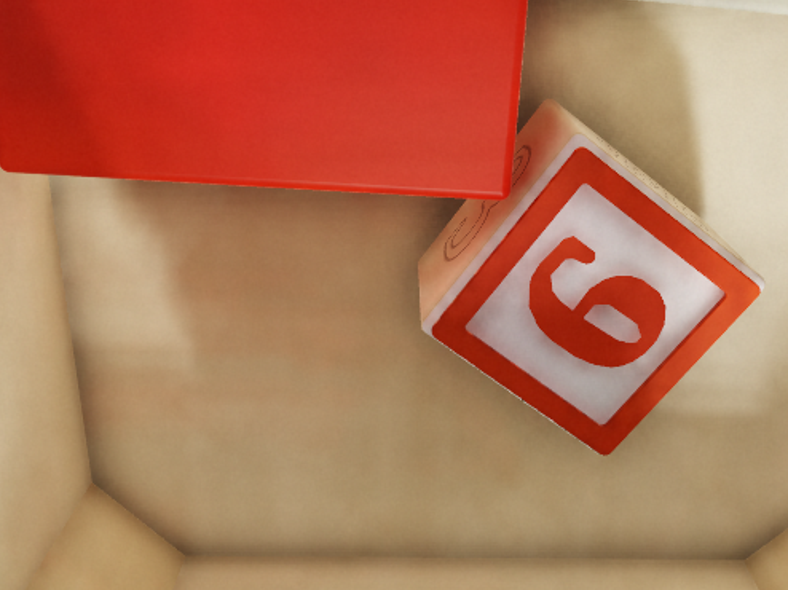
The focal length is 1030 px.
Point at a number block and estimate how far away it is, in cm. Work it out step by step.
Location: (587, 326)
Endpoints: (500, 384), (660, 186)
Size in the image = sqrt((660 - 500)^2 + (384 - 186)^2) = 255 px
Physical size ≈ 3.0 cm
Distance = focal length * physical size / size in the image = 1030 * 3.0 / 255 = 12.1 cm
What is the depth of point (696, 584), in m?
0.169
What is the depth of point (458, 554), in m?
0.175
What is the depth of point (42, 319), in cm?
14.6
